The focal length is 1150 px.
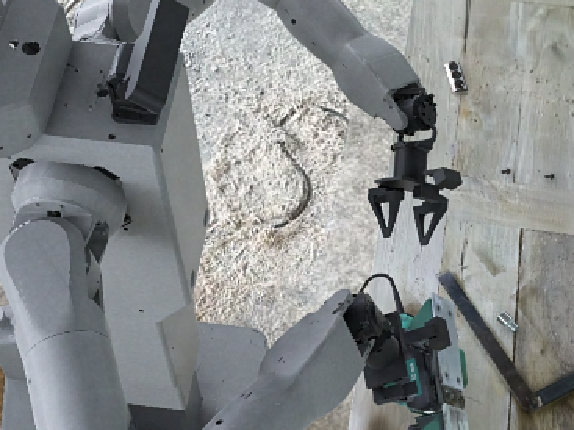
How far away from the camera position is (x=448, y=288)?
2087 mm

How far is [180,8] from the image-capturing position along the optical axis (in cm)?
151.9

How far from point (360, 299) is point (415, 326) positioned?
353 millimetres

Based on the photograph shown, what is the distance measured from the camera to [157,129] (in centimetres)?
154.1

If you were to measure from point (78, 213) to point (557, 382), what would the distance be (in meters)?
0.901

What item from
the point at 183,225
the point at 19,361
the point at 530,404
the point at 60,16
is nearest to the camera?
the point at 60,16

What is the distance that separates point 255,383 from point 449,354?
516 mm

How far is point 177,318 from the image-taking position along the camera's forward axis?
2085mm

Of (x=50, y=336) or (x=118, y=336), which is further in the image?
(x=118, y=336)

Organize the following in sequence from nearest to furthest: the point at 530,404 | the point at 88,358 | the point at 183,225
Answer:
the point at 88,358 < the point at 183,225 < the point at 530,404

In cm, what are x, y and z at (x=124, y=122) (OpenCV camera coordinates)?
(-21.6, -12.2, 154.4)

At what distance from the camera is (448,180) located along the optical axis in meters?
1.861

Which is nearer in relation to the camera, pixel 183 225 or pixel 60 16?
pixel 60 16

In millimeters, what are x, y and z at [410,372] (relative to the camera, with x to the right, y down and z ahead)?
(199, 255, 1833)

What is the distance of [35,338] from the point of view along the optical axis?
57.16 inches

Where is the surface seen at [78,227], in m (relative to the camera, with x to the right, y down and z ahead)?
(-0.279, 0.017, 1.561)

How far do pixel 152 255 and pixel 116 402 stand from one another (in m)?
0.375

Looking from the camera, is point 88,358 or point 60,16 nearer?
point 88,358

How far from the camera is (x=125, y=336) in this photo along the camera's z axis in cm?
200.1

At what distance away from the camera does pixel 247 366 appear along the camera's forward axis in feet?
8.545

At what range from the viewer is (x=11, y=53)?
1.514m

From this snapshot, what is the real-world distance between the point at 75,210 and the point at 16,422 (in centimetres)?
93.7

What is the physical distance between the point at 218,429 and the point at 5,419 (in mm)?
1079
